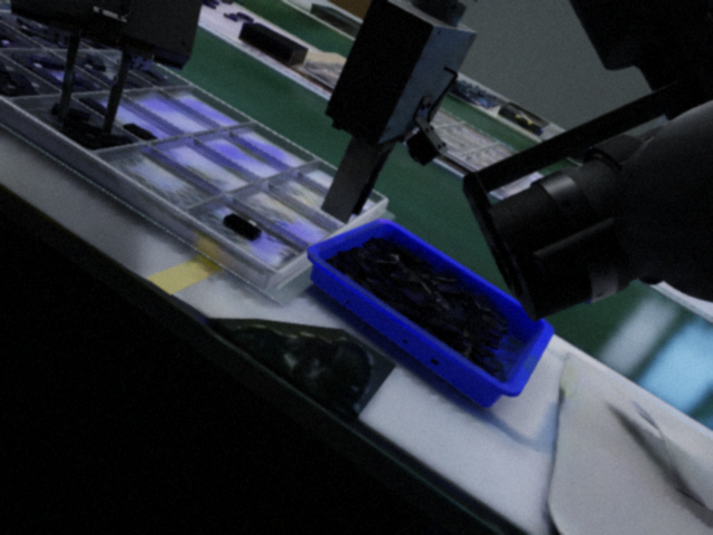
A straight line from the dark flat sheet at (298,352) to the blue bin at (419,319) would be five inches long.
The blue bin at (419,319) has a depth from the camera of twenty-one inches.
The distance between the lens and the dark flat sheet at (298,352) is eighteen inches.
